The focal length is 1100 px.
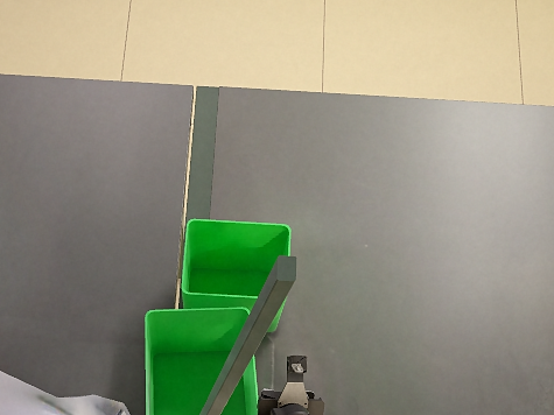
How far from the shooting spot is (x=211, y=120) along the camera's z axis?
2.34 m

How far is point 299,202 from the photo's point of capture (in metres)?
2.26

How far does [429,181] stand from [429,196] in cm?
3.5

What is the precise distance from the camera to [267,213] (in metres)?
2.24

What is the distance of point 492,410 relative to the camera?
2.09m

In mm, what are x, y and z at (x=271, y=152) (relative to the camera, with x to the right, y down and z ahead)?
(-12, -116, 2308)

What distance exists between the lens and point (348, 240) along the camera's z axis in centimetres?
222.6

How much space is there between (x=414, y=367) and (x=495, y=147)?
528mm

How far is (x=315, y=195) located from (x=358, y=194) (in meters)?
0.09

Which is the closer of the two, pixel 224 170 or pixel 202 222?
pixel 202 222

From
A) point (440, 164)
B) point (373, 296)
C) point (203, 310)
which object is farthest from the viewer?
point (440, 164)

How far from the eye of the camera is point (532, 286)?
220.3 centimetres

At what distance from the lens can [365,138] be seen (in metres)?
2.33

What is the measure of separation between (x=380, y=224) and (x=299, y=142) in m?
0.25

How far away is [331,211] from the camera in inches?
88.72

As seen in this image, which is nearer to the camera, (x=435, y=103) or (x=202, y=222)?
(x=202, y=222)

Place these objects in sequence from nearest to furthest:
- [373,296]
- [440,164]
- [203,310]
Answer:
[203,310]
[373,296]
[440,164]

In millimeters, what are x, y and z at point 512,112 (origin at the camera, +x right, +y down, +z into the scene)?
(507, -204, 2381)

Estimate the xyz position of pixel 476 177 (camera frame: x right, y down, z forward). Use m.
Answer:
(0.416, -0.062, 2.306)

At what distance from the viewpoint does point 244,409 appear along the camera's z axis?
6.746 feet

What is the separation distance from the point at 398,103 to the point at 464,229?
1.050 ft

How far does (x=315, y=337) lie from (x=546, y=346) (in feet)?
1.47
